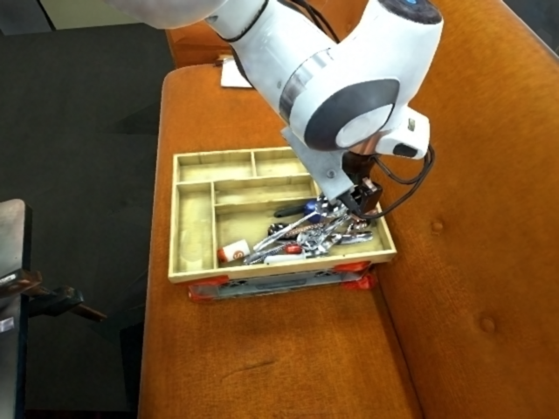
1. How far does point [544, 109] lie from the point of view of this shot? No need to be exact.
51 centimetres
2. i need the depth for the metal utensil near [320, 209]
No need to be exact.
66 centimetres
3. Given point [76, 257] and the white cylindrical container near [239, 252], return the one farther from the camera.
Point [76, 257]
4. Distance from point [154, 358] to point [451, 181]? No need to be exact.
70 centimetres
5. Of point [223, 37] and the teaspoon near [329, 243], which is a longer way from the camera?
The teaspoon near [329, 243]
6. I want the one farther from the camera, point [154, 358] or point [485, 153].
Point [154, 358]
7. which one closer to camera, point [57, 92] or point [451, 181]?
Point [451, 181]
